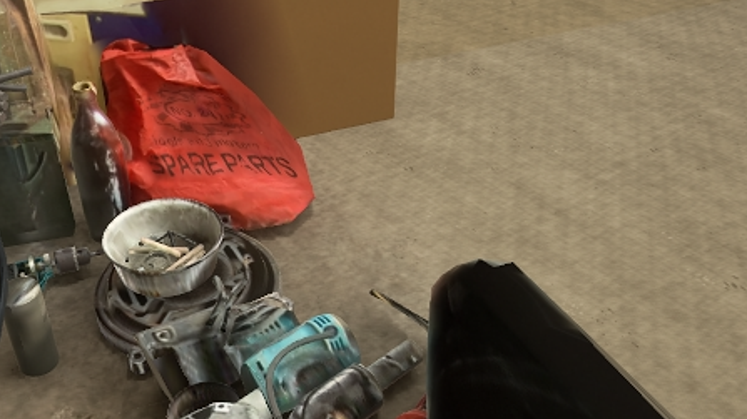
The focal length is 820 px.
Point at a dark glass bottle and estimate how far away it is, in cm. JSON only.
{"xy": [101, 162], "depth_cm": 115.5}
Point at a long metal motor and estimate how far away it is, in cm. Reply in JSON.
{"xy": [343, 403], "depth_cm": 90.8}
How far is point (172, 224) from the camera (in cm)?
118.3
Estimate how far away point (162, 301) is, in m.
1.075
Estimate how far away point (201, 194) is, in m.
1.225
